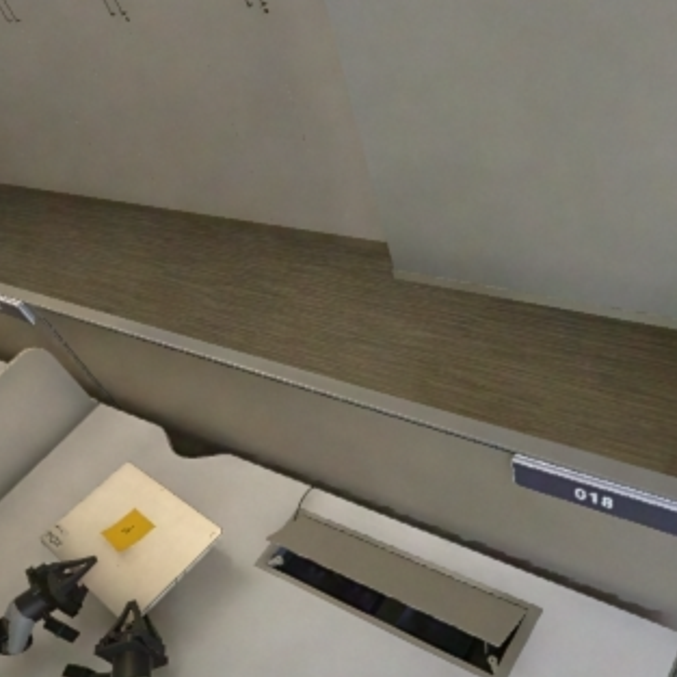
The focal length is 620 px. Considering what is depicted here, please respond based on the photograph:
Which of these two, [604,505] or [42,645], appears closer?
[604,505]

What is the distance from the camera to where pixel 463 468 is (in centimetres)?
86.6

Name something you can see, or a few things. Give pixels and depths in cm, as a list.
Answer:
- closed silver laptop (128, 567): 103.9 cm
- blue desk sign (604, 496): 69.3 cm

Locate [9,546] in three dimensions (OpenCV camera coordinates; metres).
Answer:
(-0.683, 0.453, 1.309)

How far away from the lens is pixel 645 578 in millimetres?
764

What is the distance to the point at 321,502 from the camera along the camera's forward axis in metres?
1.14

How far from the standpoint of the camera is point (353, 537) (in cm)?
105.1

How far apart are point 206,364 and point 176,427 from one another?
407 millimetres

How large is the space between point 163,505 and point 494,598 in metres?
0.62

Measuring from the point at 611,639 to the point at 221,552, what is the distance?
70.5cm

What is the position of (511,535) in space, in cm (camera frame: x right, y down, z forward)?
(27.7, 31.3, 90.7)

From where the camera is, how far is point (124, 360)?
4.534 feet

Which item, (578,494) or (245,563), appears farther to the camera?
(245,563)

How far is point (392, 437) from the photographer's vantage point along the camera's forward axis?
933 mm

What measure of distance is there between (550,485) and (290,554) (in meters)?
0.60

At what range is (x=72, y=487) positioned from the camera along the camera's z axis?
1.39 meters

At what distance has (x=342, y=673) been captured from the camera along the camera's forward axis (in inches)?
33.57
